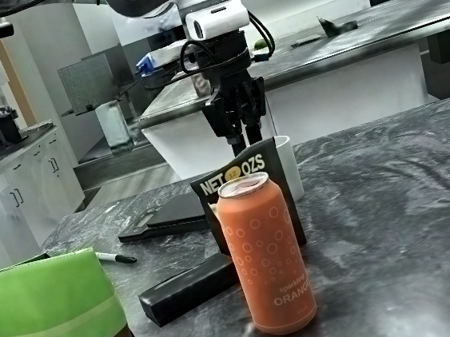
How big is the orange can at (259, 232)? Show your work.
Actual size ~ 16.1 cm
Endpoints: (241, 177), (292, 332)
Size in pixels = sqrt((292 - 241)**2 + (332 - 177)**2) = 163 px
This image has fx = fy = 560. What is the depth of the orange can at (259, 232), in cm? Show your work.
Distance from the camera = focal length * actual size / size in pixels = 560 * 16.1 / 163 = 55.3 cm
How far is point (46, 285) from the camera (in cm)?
40.0
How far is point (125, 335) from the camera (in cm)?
43.5
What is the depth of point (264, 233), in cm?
52.1
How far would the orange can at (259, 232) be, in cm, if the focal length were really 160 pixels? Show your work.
Distance from the camera = focal length * actual size / size in pixels = 160 * 16.1 / 163 = 15.8 cm
